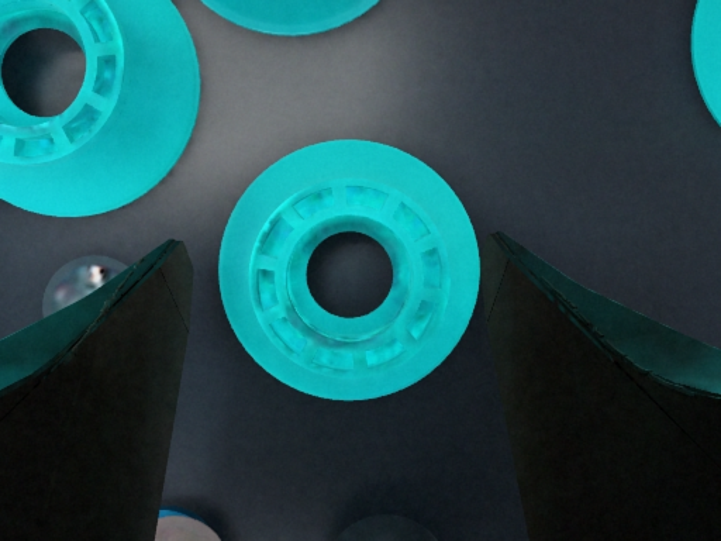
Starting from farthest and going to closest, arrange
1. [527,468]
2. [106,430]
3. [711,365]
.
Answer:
[527,468]
[106,430]
[711,365]

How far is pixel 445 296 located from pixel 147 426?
0.214 feet

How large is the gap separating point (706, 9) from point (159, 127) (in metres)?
0.130

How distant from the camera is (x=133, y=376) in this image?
0.377 feet

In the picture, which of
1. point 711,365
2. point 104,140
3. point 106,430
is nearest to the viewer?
point 711,365

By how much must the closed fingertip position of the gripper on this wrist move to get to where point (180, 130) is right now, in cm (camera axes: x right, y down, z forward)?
(-3.7, -2.5, 2.9)

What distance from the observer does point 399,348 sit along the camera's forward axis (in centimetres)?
16.0

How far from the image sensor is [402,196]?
15.3 cm

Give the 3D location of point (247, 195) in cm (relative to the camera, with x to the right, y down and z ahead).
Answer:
(-2.7, -1.8, 17.6)

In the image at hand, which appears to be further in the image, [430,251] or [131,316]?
[430,251]

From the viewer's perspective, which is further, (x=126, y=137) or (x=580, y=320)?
(x=126, y=137)

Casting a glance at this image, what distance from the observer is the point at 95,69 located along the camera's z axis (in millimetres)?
150

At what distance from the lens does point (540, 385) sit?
0.115 m

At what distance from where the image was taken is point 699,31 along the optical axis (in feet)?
0.575

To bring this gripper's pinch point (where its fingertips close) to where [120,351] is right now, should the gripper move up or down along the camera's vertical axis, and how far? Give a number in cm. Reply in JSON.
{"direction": "down", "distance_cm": 2.0}

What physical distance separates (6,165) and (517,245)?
110 mm

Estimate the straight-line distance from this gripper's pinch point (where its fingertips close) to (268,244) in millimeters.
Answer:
20

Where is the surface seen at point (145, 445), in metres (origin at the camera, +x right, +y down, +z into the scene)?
(-0.035, 0.029, 0.122)

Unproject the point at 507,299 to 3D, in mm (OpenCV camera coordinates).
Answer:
(26, 5, 131)

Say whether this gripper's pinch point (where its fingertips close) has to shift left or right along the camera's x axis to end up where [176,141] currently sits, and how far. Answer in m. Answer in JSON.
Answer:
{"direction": "left", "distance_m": 0.038}

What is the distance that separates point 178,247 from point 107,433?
0.153 feet

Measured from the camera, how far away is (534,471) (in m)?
0.121

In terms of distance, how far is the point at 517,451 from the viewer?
0.430 ft

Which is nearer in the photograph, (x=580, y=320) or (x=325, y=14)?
(x=580, y=320)

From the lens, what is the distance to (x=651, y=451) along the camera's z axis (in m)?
0.077
